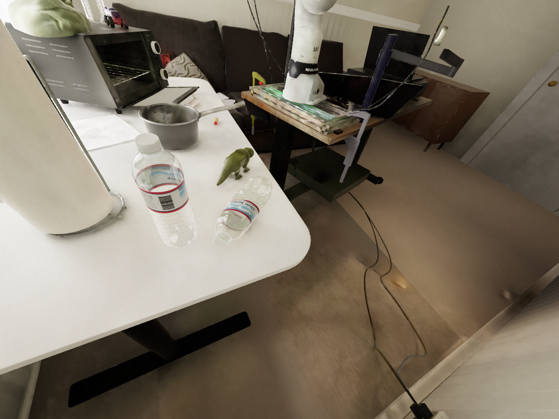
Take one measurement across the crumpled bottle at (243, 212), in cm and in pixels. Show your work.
Actual size ≈ 6.0 cm
Edges: (229, 201), (253, 220)
Size in the image = √((253 - 229)² + (220 - 201)²) = 31 px
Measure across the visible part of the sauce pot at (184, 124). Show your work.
Actual size ≈ 12.3 cm
Edges: (191, 107), (192, 146)
Size in the image = √((192 - 191)² + (146 - 107)²) = 39 px
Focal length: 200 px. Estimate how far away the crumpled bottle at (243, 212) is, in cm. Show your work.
Distance = focal length × actual size / size in the image = 200 × 6.0 / 31 = 38.7 cm
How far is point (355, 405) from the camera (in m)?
0.811
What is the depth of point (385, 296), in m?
1.160
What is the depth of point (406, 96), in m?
0.903
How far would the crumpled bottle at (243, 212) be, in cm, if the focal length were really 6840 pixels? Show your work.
Distance = focal length × actual size / size in the image = 6840 × 6.0 / 31 = 1323.9 cm
